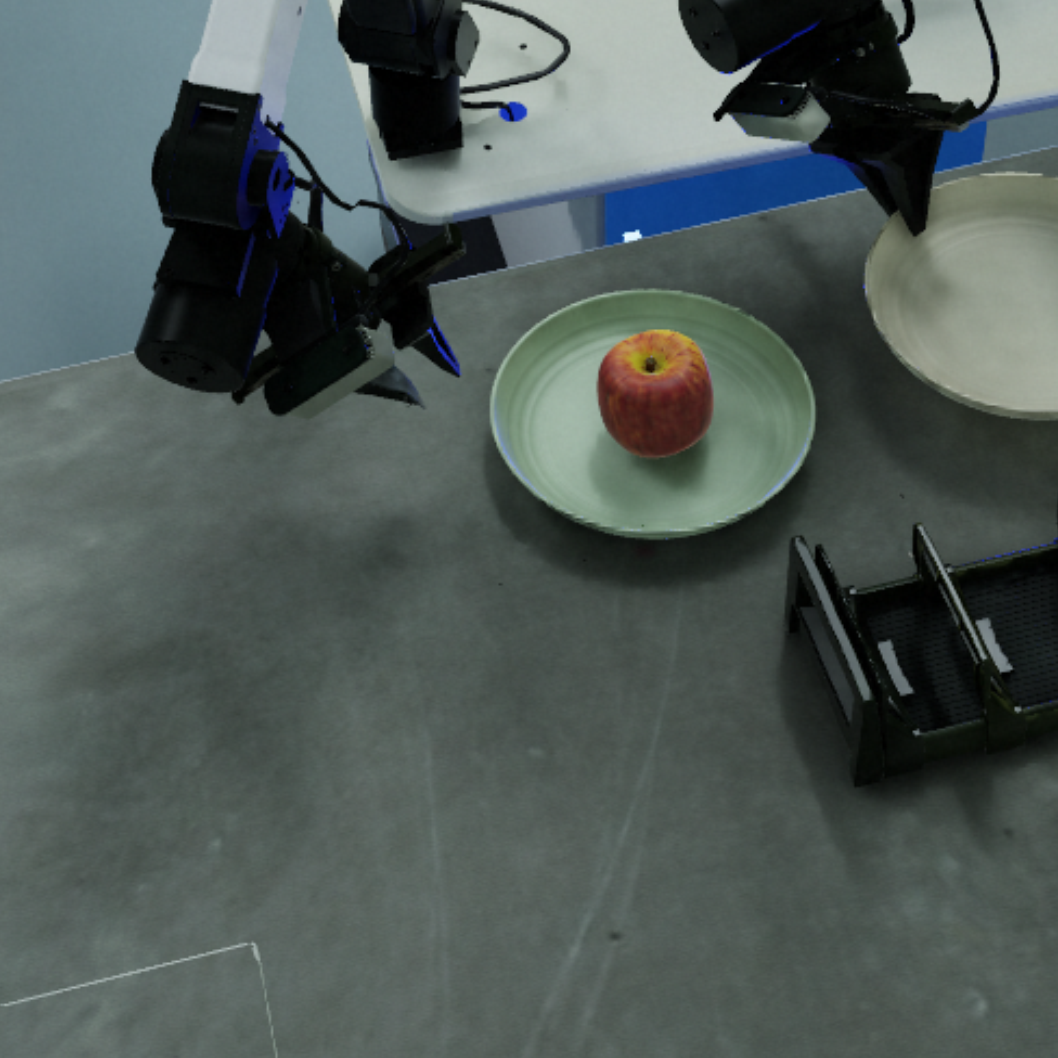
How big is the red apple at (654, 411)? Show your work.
Physical size ≈ 7.7 cm
Opposite edges: (654, 329), (654, 457)
Size in the image = 457 − 329 = 128 px
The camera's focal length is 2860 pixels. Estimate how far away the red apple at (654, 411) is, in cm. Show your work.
Distance = focal length × physical size / size in the image = 2860 × 7.7 / 128 = 172.0 cm
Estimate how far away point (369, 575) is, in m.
1.693
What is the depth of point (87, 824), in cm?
158.1
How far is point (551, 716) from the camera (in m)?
1.614
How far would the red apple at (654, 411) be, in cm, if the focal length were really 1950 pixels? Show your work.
Distance = focal length × physical size / size in the image = 1950 × 7.7 / 128 = 117.3 cm
